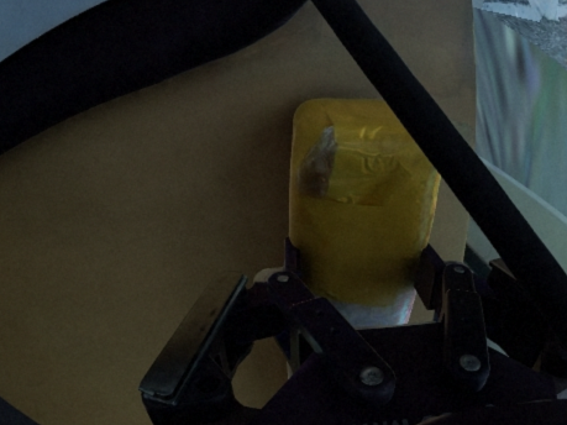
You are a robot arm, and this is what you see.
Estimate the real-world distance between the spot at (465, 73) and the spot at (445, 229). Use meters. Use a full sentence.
The 3D distance between the spot at (465, 73) and the spot at (445, 229) comes to 0.117 metres.
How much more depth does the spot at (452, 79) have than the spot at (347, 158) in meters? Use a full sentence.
Relative to the spot at (347, 158), the spot at (452, 79) is further back by 0.061 metres.
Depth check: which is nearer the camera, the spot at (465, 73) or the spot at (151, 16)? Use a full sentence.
The spot at (465, 73) and the spot at (151, 16) differ in depth, and the closer of them is the spot at (151, 16).
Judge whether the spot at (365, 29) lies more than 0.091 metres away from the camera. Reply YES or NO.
NO
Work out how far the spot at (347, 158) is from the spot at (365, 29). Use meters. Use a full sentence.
The spot at (365, 29) lies at a distance from the spot at (347, 158) of about 0.079 metres.
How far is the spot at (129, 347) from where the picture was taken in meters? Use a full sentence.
The z-distance from the camera to the spot at (129, 347) is 0.228 metres.
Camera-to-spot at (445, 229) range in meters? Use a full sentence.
The spot at (445, 229) has a depth from the camera of 0.242 metres.
